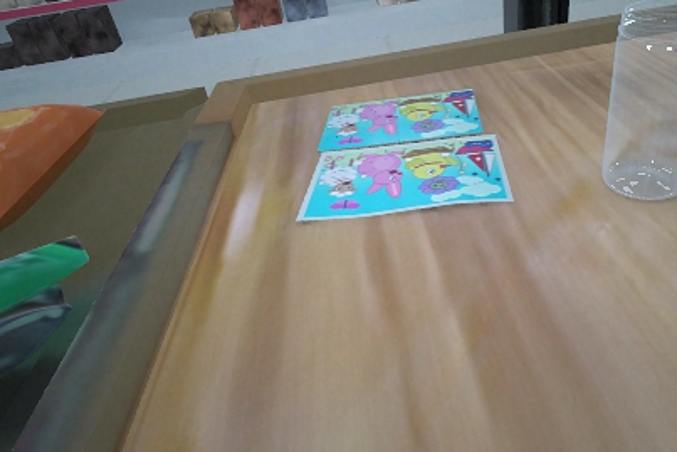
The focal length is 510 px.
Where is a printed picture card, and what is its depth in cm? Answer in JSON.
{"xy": [476, 165], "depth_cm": 40.7}
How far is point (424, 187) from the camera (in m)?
0.390
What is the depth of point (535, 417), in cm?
22.5
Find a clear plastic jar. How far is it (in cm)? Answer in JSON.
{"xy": [664, 56], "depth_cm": 28.8}
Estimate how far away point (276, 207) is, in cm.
39.9
